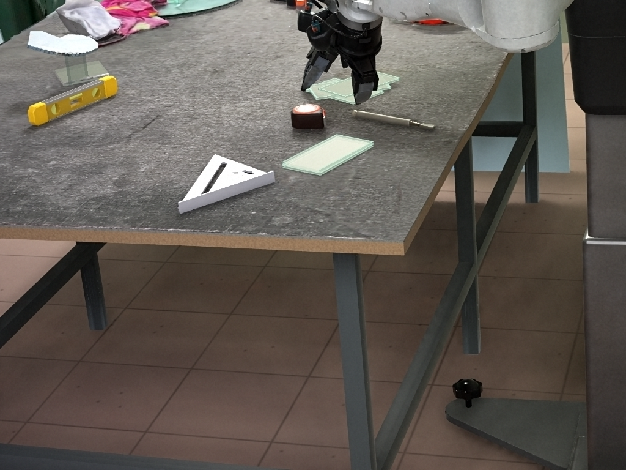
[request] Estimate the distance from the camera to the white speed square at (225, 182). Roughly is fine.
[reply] From the viewpoint of this photo, the white speed square at (225, 182) is 8 feet away.
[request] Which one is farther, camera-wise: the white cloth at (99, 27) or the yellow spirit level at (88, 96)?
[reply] Seen from the camera, of the white cloth at (99, 27) and the yellow spirit level at (88, 96) the further one is the white cloth.
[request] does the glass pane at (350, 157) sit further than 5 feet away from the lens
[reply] yes
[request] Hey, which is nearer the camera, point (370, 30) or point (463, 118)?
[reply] Of point (463, 118) and point (370, 30), the one nearer the lens is point (370, 30).
